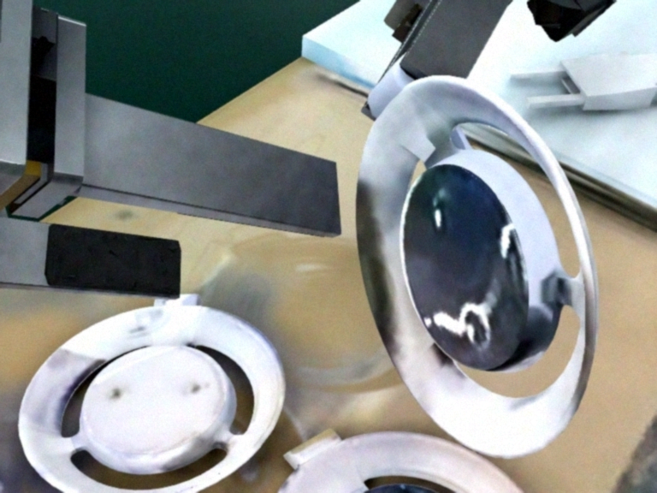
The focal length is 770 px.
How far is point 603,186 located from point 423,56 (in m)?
0.33

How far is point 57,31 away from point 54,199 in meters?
0.04

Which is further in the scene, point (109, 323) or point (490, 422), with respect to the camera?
point (109, 323)

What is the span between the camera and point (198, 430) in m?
0.39

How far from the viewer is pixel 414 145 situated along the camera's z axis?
0.978 ft

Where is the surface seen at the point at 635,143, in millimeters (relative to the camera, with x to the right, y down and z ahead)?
(238, -80, 597)

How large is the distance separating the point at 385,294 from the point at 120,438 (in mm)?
155

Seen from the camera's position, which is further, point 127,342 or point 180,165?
point 127,342

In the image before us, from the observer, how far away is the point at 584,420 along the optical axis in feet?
1.46

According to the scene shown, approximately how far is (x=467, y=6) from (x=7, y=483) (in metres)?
0.32

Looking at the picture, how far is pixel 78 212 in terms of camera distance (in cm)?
53.0

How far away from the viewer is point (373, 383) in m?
0.45

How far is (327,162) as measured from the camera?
0.767 ft

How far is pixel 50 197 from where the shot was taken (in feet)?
0.53

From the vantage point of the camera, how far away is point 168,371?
415 millimetres

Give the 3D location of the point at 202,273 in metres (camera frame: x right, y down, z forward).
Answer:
(-0.082, 0.017, 0.500)

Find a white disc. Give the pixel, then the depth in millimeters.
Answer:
(165, 399), 398 millimeters

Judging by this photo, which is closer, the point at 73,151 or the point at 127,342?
the point at 73,151
